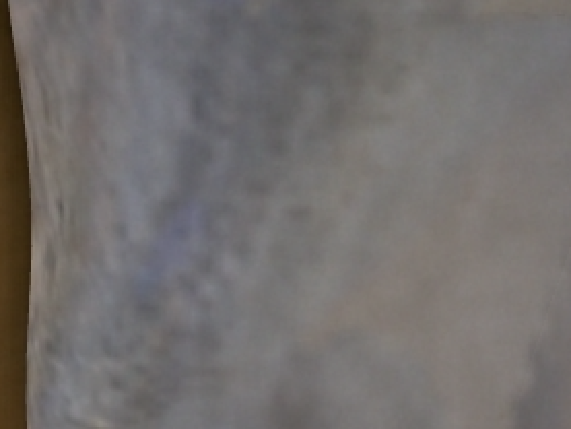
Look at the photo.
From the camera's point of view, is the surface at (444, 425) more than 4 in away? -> Nope
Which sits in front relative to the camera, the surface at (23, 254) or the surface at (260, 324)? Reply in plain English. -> Weighing the surface at (23, 254) against the surface at (260, 324) for camera distance, the nearer is the surface at (260, 324).
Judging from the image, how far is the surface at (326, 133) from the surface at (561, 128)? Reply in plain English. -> The distance of the surface at (326, 133) from the surface at (561, 128) is about 0.5 in.
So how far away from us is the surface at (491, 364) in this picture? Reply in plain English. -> The z-distance from the camera to the surface at (491, 364) is 2.5 in.
